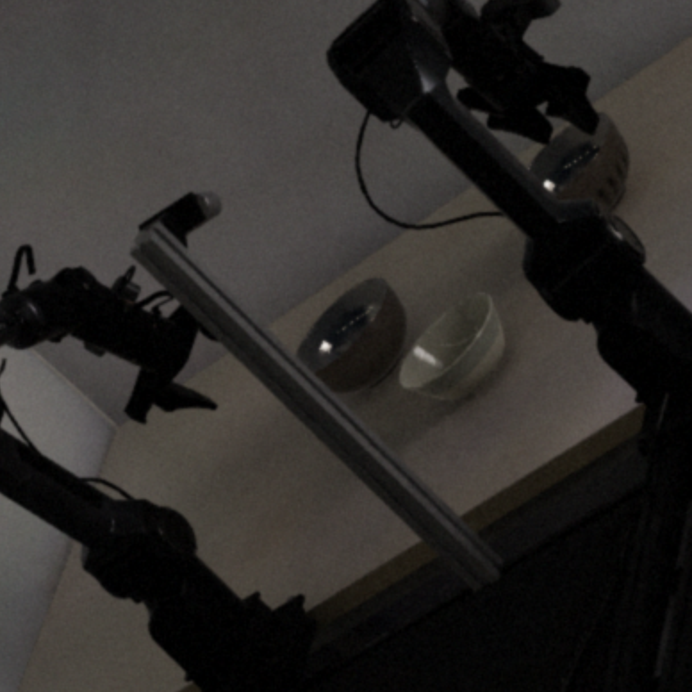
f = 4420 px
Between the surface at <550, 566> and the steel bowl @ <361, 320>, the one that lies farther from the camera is the steel bowl @ <361, 320>.
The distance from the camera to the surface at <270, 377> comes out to 4.19 meters.
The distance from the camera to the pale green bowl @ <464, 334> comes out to 4.67 meters.
